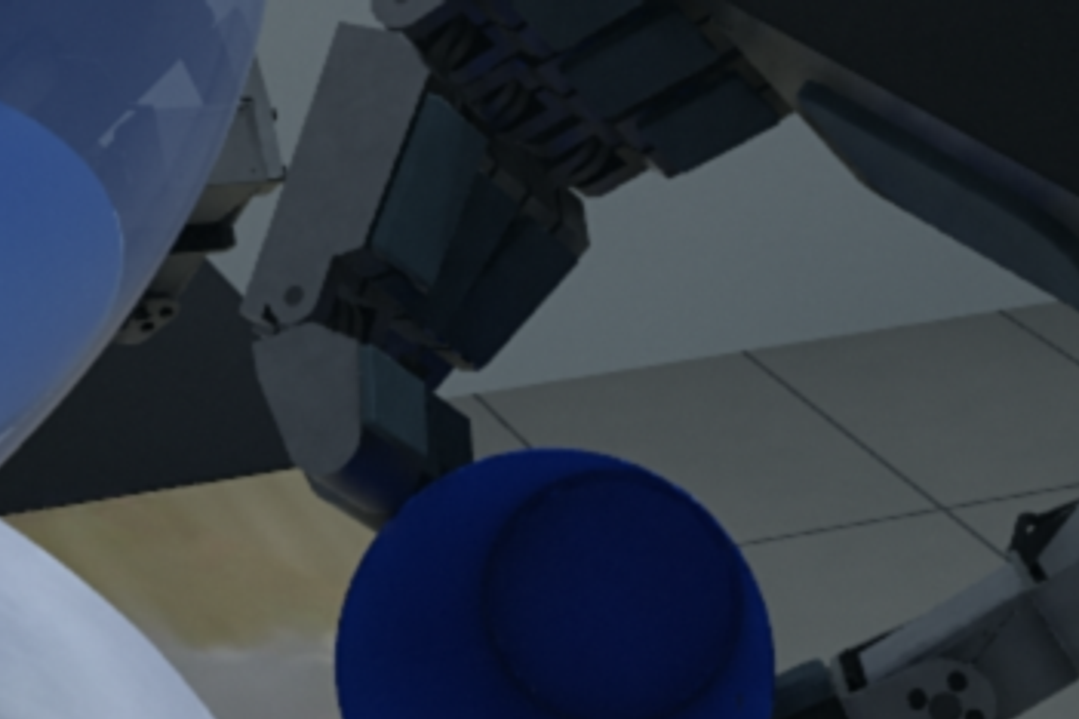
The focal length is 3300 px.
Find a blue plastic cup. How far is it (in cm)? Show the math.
Position in the image: (628, 652)
Endpoints: (335, 666), (773, 666)
Apparent size = 773 - 335 = 438 px
True size ≈ 8.5 cm
Depth = focal length * true size / apparent size = 3300 * 8.5 / 438 = 64.0 cm
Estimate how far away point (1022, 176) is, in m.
0.530
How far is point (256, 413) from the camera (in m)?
1.416
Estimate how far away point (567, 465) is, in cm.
66.6
